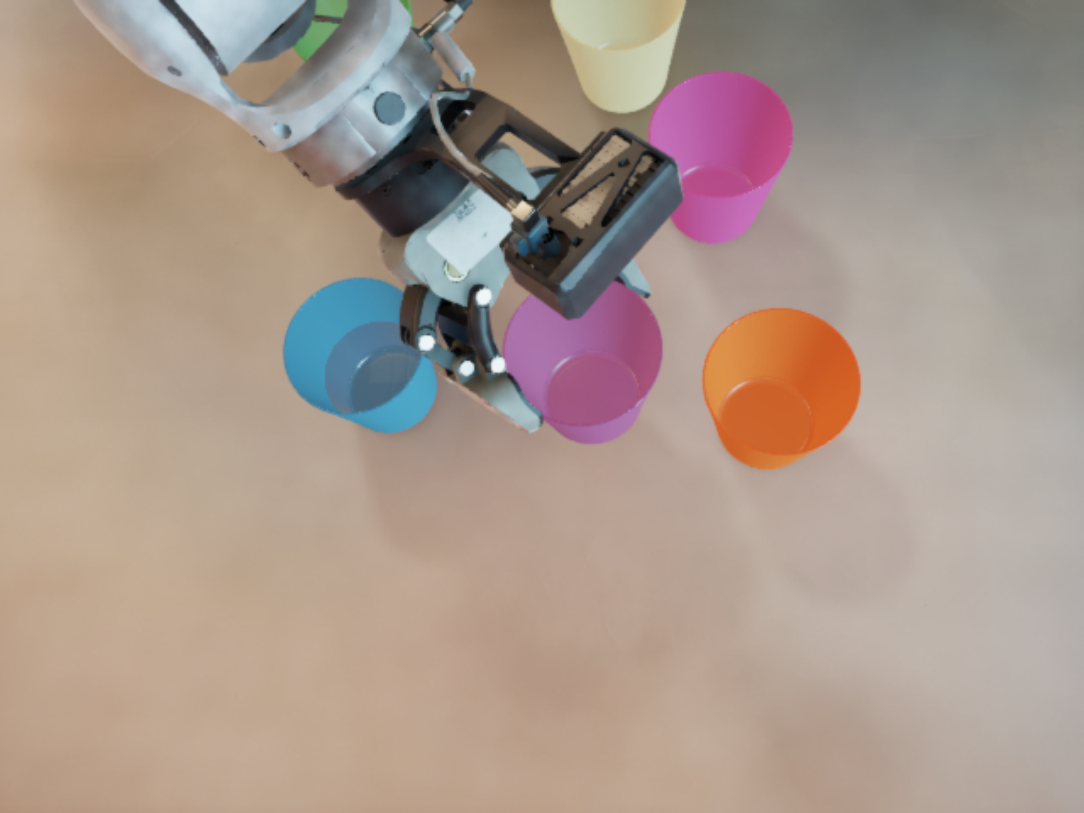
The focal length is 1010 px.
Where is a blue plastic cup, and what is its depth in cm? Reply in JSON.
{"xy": [329, 332], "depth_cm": 58.8}
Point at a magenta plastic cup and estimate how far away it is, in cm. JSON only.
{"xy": [690, 124], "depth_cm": 60.1}
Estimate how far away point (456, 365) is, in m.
0.47
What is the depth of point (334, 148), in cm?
40.1
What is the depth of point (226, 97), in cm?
39.0
